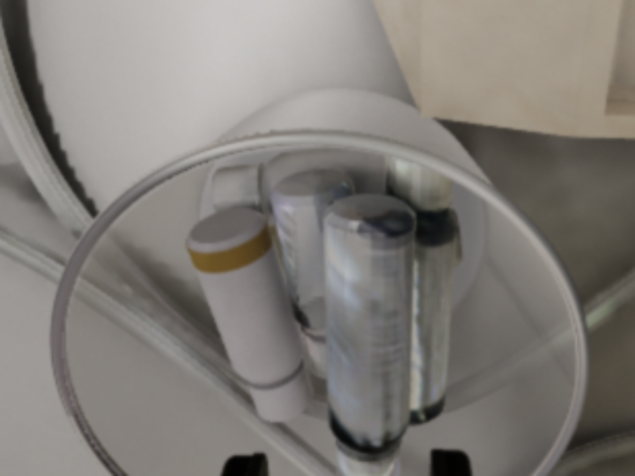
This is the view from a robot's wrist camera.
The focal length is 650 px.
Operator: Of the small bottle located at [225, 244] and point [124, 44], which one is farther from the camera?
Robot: Point [124, 44].
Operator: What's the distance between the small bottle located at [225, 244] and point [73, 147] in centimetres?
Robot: Approximately 7cm.
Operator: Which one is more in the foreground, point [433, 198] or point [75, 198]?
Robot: Point [433, 198].
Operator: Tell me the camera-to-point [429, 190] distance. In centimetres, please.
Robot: Approximately 16cm.
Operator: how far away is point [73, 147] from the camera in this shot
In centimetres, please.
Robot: Approximately 21cm.
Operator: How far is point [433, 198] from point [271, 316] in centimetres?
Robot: Approximately 5cm.
